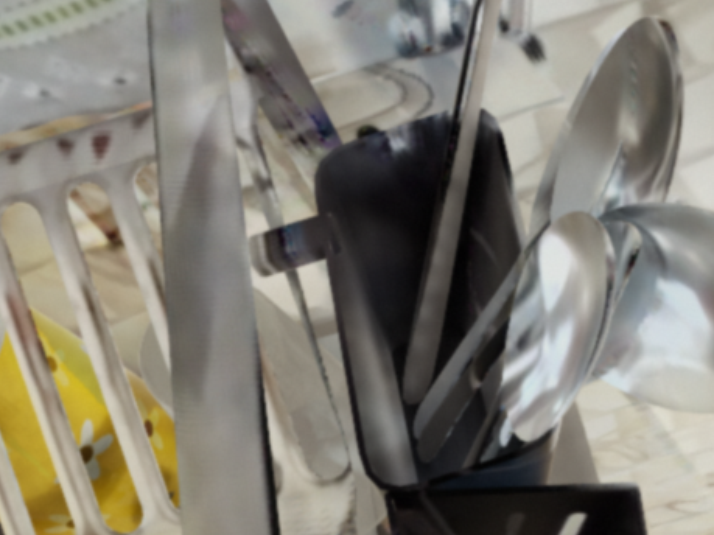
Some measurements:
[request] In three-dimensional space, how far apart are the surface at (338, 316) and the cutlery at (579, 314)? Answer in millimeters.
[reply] 117 millimetres
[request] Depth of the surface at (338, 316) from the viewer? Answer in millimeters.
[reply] 335 millimetres
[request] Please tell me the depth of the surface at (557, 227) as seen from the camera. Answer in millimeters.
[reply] 228 millimetres
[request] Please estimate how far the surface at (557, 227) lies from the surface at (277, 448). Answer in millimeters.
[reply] 181 millimetres
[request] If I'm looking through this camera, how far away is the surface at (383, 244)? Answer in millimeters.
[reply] 408 millimetres
